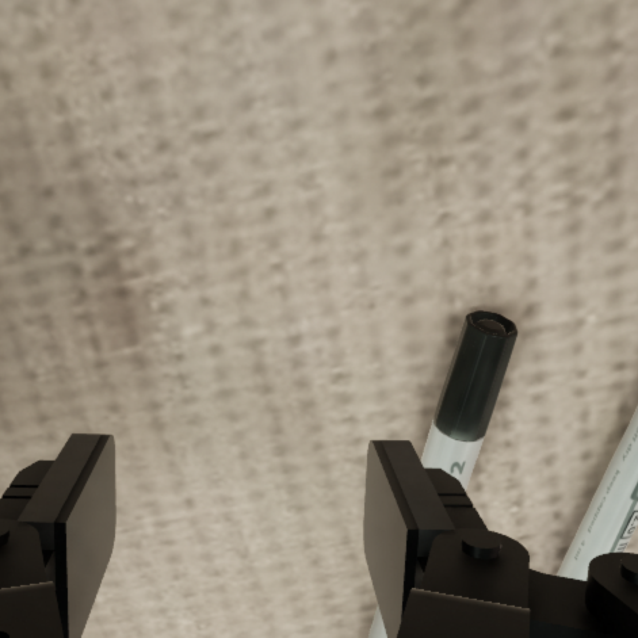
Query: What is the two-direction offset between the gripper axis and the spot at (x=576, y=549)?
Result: You'd move 0.105 metres right and 0.071 metres down.
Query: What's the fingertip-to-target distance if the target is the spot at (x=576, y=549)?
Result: I'd put it at 0.172 metres.
